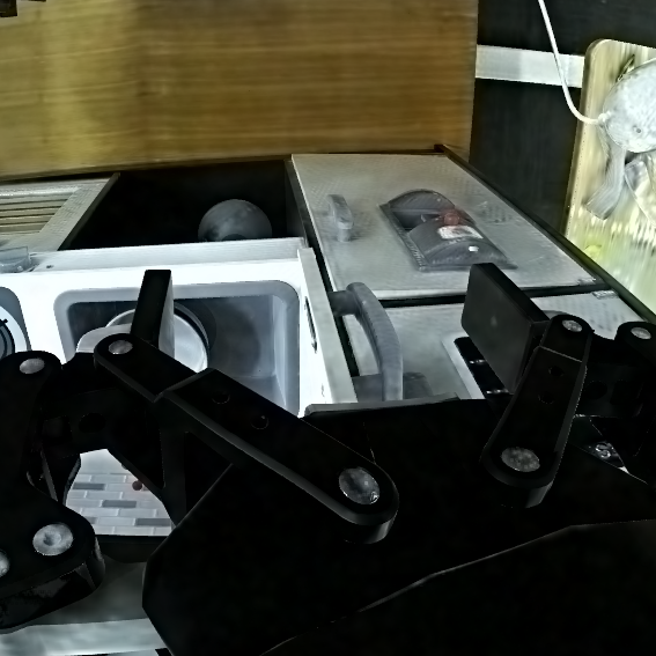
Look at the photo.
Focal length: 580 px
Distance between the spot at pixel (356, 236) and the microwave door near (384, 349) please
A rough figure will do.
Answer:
roughly 38cm
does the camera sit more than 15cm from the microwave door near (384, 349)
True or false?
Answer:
true
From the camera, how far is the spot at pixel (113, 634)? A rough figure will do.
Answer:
roughly 7cm
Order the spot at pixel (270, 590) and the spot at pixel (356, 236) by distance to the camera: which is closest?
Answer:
the spot at pixel (270, 590)
